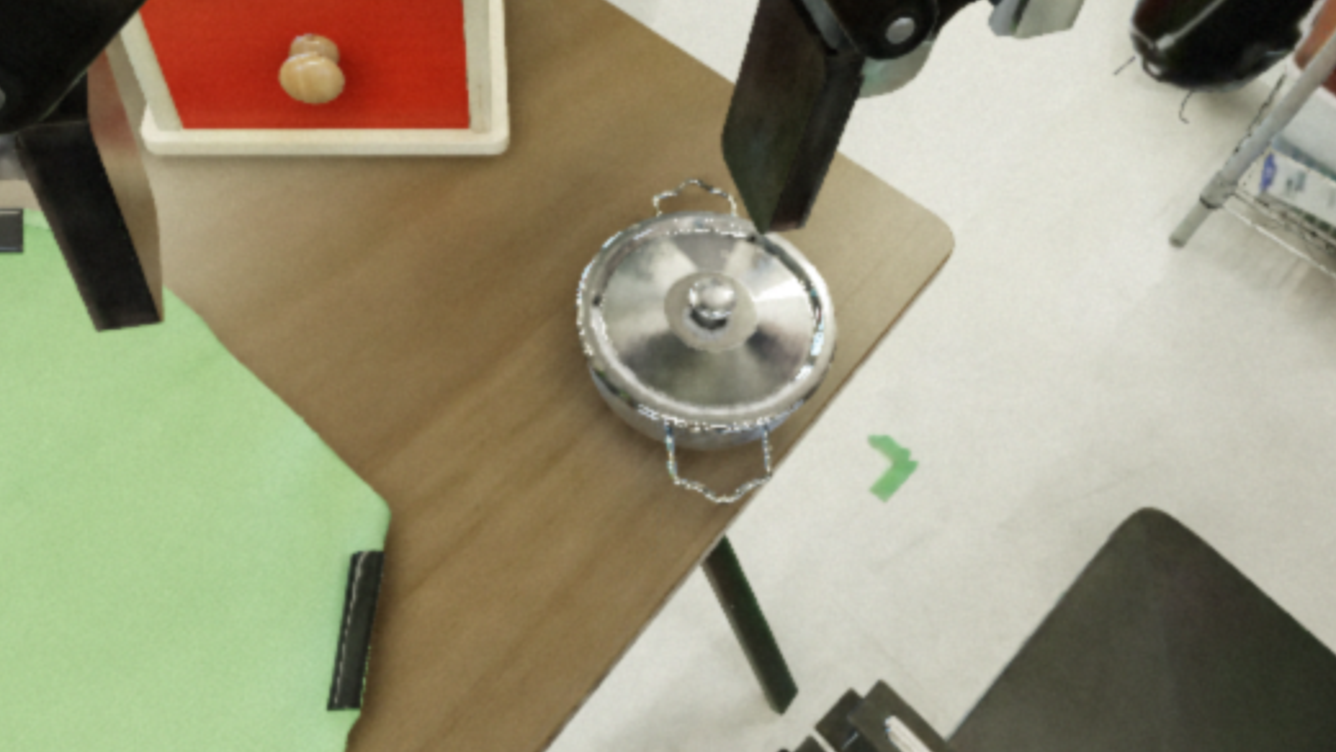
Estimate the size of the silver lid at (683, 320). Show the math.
Physical span ≈ 9.8 cm
Opposite edges: (579, 320), (836, 320)
Apparent span = 836 − 579 = 257 px
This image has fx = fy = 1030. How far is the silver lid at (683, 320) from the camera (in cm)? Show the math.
Depth = focal length × physical span ÷ apparent span = 1030 × 9.8 ÷ 257 = 39.3 cm
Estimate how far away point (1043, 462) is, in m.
1.254
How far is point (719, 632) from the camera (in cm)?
105.9
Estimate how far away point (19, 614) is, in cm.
31.4
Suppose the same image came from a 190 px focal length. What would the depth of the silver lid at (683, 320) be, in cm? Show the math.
Depth = focal length × physical span ÷ apparent span = 190 × 9.8 ÷ 257 = 7.2 cm
